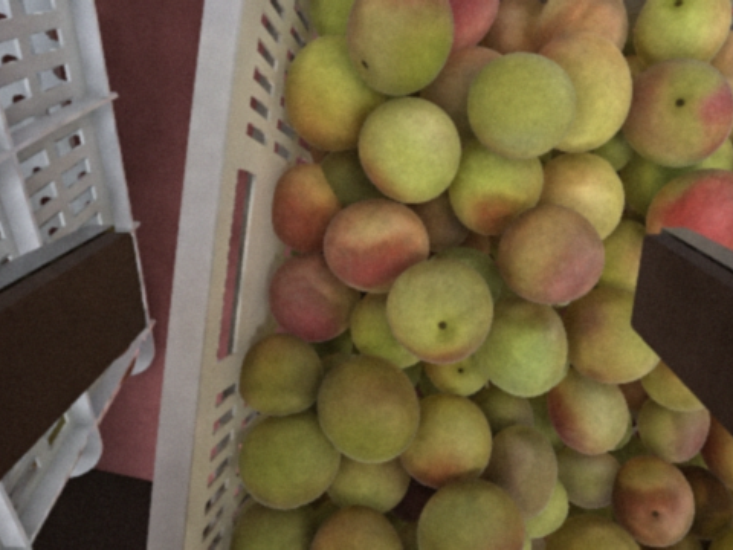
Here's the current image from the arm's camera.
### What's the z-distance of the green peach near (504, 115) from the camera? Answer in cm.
26.9

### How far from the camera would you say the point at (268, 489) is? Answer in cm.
30.6

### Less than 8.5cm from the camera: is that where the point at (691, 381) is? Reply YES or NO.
YES

